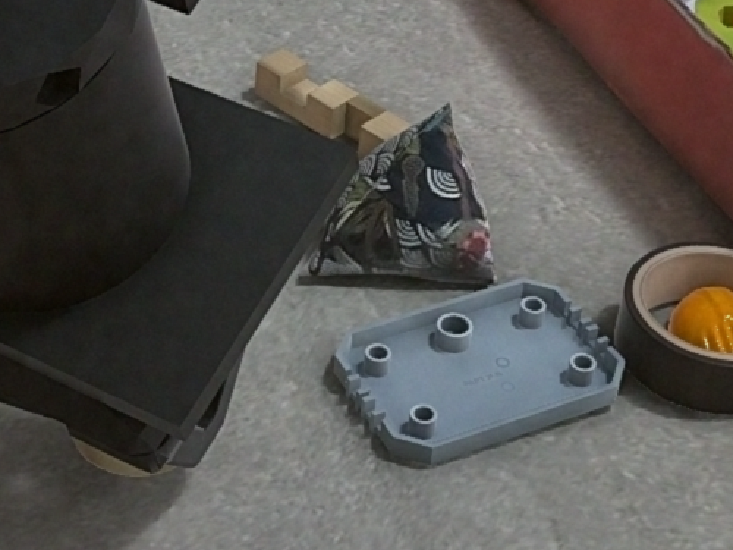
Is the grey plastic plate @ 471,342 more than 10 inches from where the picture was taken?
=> Yes
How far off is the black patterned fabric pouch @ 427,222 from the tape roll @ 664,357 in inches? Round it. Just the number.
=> 3
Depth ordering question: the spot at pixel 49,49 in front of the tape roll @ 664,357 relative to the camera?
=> Yes
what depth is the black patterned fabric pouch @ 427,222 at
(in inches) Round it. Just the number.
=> 19
